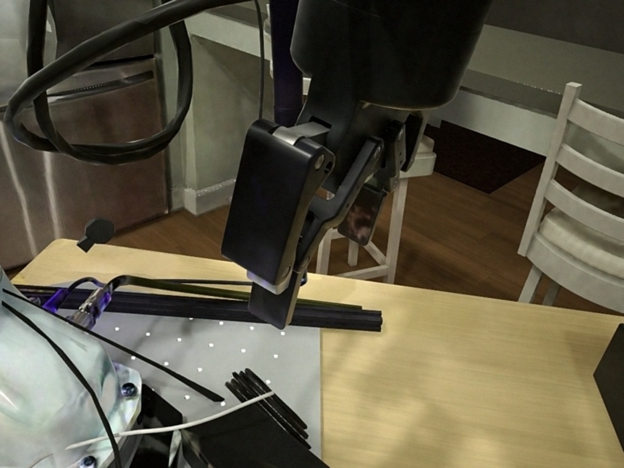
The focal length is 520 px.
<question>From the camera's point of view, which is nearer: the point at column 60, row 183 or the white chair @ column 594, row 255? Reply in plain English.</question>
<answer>The white chair @ column 594, row 255, I think.</answer>
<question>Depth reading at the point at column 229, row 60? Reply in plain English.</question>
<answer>I'd estimate 208 centimetres.</answer>
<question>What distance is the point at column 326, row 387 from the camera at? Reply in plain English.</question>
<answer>60 centimetres, roughly.</answer>
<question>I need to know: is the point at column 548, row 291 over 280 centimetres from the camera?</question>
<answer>No</answer>
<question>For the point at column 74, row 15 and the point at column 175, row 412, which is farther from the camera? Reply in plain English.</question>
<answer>Probably the point at column 74, row 15.</answer>
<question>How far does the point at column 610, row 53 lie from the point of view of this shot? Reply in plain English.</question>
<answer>It's 148 centimetres away.</answer>
